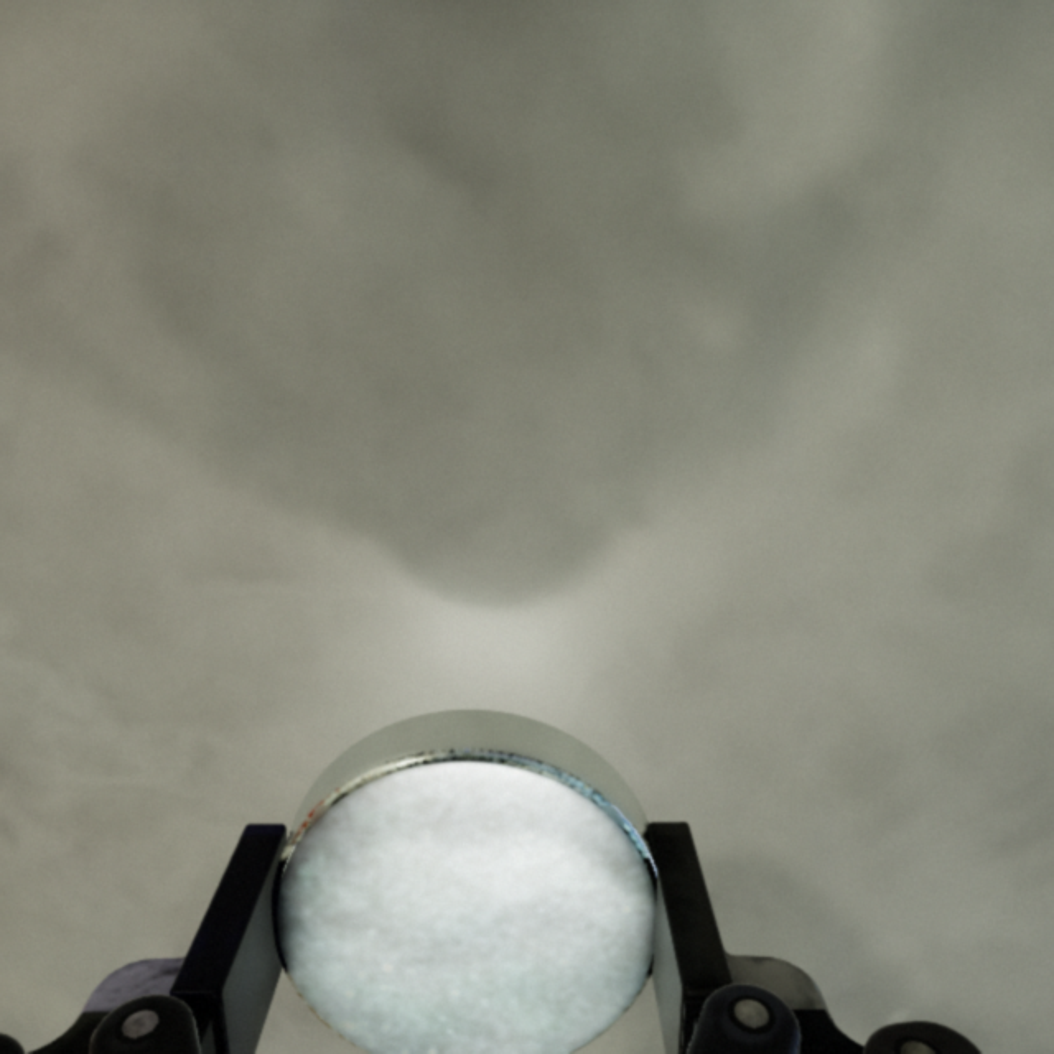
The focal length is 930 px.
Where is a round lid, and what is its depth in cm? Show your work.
Location: (381, 911)
Opposite edges: (273, 881), (657, 881)
Apparent size = 657 − 273 = 384 px
Real size ≈ 6.0 cm
Depth = focal length × real size ÷ apparent size = 930 × 6.0 ÷ 384 = 14.5 cm
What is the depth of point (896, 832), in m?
0.27
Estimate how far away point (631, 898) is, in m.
0.15
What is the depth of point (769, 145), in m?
0.22
